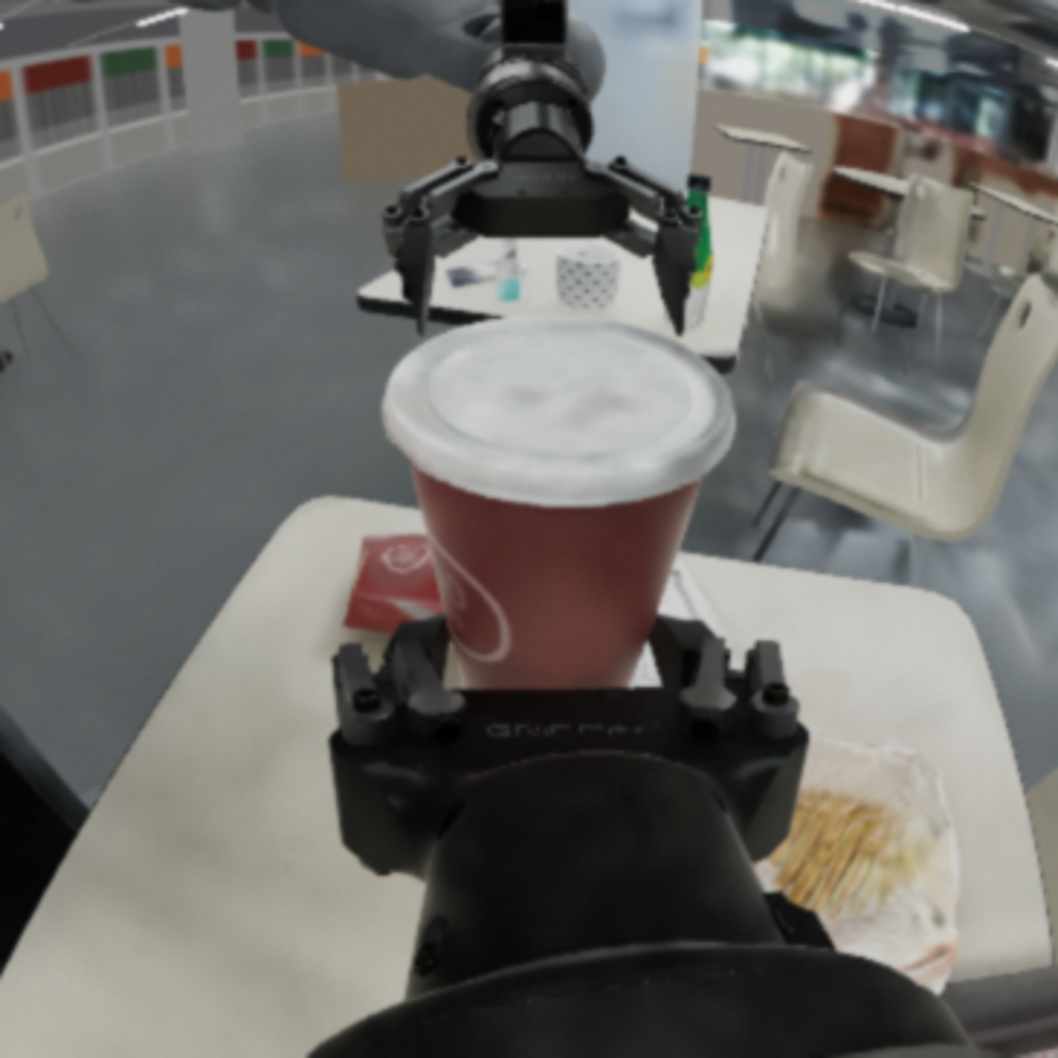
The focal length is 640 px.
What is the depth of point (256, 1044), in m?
0.217
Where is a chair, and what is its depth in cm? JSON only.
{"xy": [897, 473], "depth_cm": 113.2}
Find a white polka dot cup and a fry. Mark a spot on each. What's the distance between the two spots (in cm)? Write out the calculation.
White polka dot cup: pixel (584, 285), depth: about 84.9 cm
Fry: pixel (801, 882), depth: about 25.2 cm
Gap across the image: about 48.3 cm
Depth gap = 84.9 - 25.2 = 59.7 cm
Straight-line distance = sqrt(gap across the image^2 + depth gap^2) = sqrt(48.3^2 + 59.7^2) = 76.8 cm
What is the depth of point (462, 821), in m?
0.082
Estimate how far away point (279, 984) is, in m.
0.245
